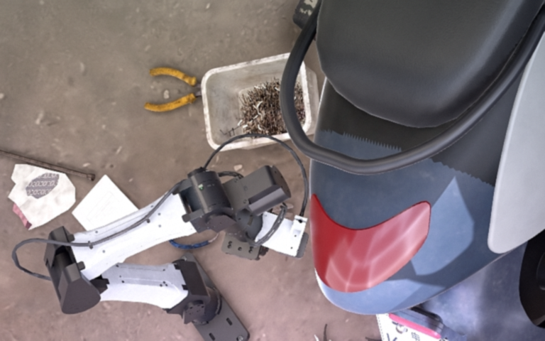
### Verify: width of the torn white packaging at 27,185 > 0.66 ft? (yes/no)
no

### If I'm looking through this camera, how far away is the yellow handled cutting pliers? In feet, please.
9

